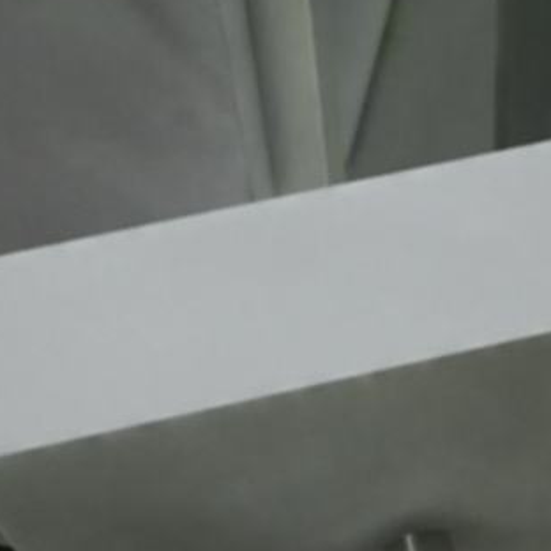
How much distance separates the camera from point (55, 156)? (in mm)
439 mm
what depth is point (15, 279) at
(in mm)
118 mm
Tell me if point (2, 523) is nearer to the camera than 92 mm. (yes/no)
No
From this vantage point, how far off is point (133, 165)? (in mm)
432 mm
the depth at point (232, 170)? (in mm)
420 mm
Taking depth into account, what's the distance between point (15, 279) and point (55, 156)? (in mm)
327 mm
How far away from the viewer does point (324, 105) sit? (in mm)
419 mm
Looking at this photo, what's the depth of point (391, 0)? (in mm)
1020 mm
